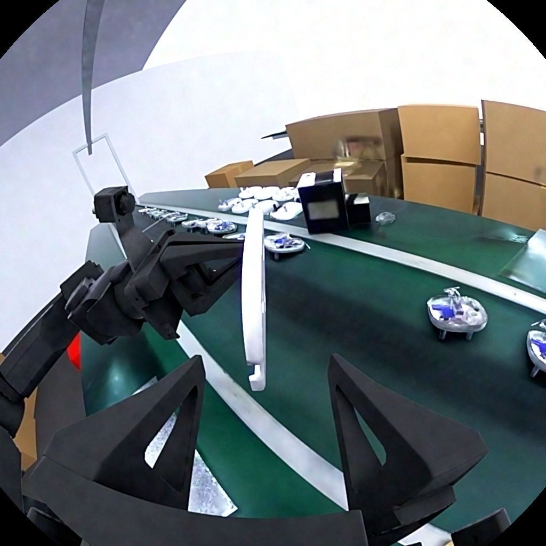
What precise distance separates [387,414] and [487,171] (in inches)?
52.92

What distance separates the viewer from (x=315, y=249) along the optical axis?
633mm

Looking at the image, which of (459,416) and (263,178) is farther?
(263,178)

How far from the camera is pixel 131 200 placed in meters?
0.165

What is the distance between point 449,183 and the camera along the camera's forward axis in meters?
1.150

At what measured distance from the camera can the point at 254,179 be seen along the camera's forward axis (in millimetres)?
1787

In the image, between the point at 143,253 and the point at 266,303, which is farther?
the point at 266,303

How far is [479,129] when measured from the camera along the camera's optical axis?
0.788m

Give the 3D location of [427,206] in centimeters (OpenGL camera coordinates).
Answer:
(47.2, 20.2, -60.3)

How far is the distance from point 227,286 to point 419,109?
5.009 feet

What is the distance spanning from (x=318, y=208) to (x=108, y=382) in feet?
2.240

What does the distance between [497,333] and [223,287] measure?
0.452 m

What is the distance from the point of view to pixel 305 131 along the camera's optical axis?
64.52 inches

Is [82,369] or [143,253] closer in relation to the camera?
[143,253]

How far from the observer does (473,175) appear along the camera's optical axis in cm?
98.7

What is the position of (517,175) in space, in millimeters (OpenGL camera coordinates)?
(1152, 459, -629)

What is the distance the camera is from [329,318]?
0.441 meters

